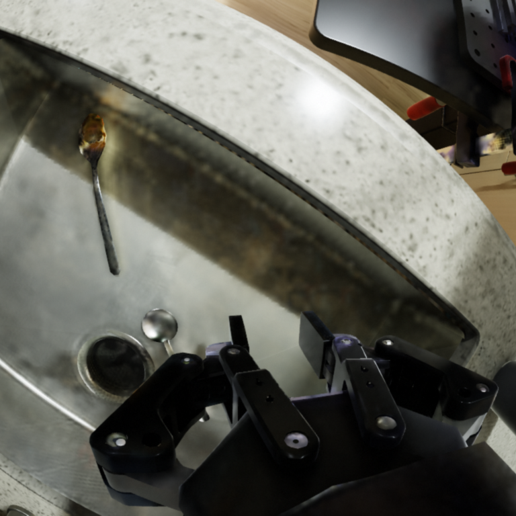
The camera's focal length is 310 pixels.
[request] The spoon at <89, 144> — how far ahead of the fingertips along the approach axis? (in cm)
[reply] about 18.7 cm
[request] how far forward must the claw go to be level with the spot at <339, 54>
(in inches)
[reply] about 2.7 in
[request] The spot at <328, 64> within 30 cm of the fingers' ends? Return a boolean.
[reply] true
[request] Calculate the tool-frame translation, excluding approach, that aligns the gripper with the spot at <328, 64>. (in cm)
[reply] 4.8 cm to the right, 16.7 cm up
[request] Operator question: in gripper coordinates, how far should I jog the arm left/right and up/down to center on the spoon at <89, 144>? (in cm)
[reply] 17.0 cm to the left, 13.4 cm up
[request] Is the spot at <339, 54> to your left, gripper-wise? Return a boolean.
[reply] false
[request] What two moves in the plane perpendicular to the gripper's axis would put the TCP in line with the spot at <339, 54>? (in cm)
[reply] 6.9 cm to the right, 19.1 cm up
